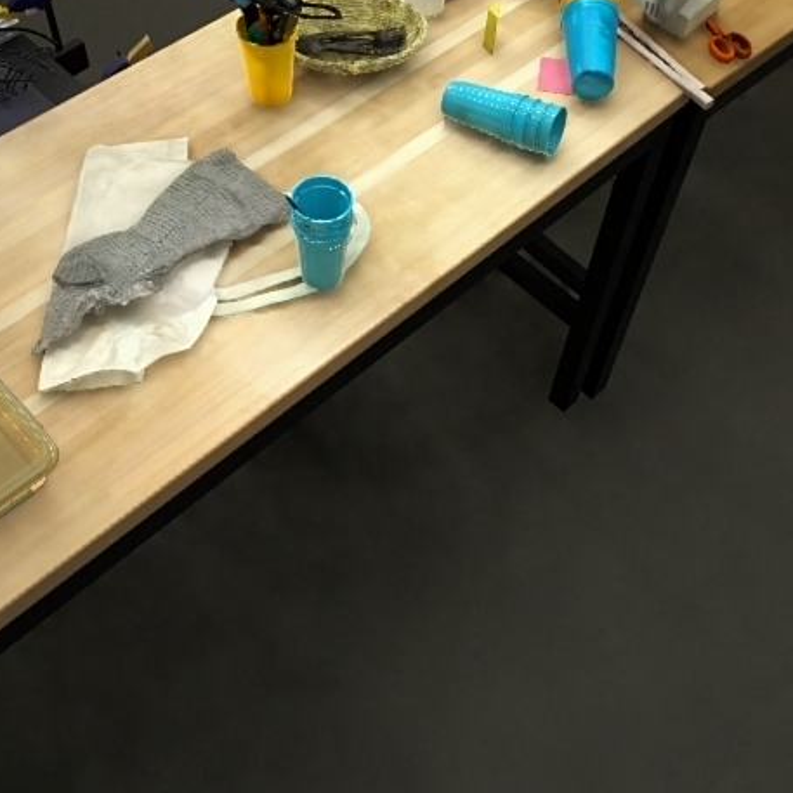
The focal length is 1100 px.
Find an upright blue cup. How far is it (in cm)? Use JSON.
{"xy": [314, 198], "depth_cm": 136.2}
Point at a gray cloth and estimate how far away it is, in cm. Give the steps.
Position in the image: (184, 217)
Edge pixels: (50, 297), (261, 178)
Apparent size = √((261 − 50)² + (297 − 178)²) = 242 px
Physical size ≈ 32.4 cm
Depth = focal length × physical size ÷ apparent size = 1100 × 32.4 ÷ 242 = 147.3 cm
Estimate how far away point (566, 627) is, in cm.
219.0
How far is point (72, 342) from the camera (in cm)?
133.8
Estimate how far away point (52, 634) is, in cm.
211.8
